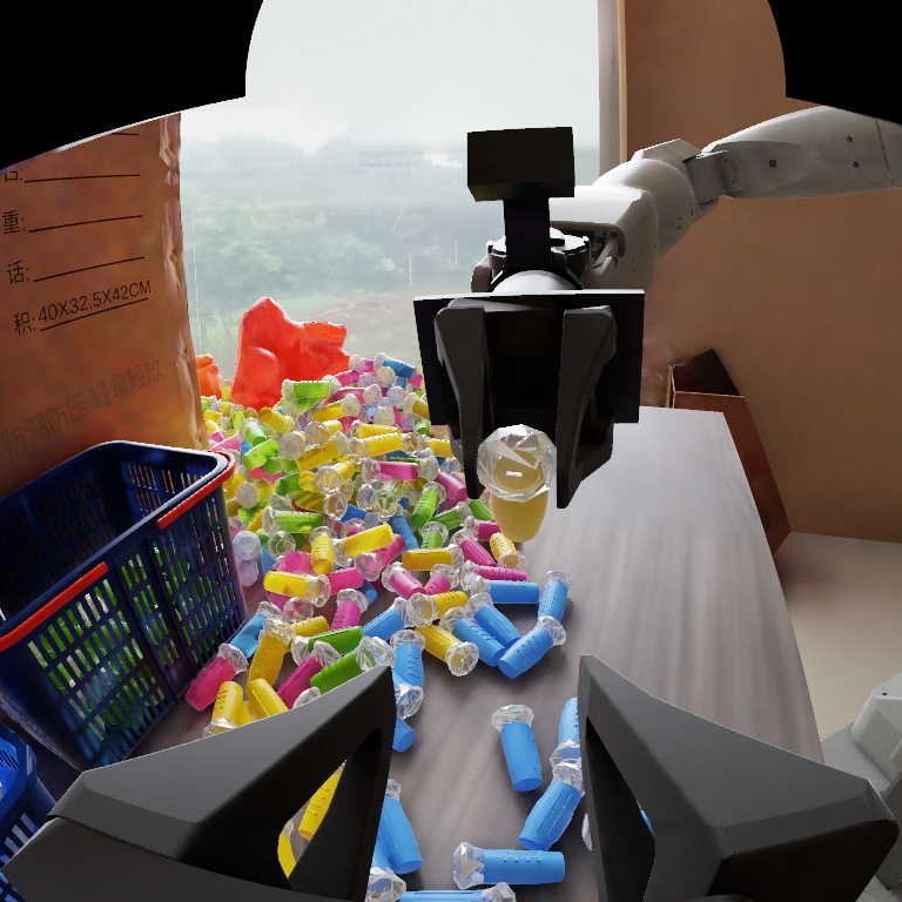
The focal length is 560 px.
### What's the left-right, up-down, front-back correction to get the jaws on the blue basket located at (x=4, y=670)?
I'd say 257 millimetres to the left, 76 millimetres down and 55 millimetres forward.

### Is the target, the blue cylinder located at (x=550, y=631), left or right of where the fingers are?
Right, I think.

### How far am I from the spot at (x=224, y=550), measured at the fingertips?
332 millimetres, roughly.

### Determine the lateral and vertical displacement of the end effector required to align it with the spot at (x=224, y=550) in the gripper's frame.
In gripper coordinates, pointing the fingers straight at the spot at (x=224, y=550) calls for a shift of 209 millimetres to the left and 81 millimetres down.

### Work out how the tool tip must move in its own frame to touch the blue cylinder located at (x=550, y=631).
Measured from the fingertips in the gripper's own frame, the blue cylinder located at (x=550, y=631) lies 32 millimetres to the right, 140 millimetres down and 250 millimetres forward.

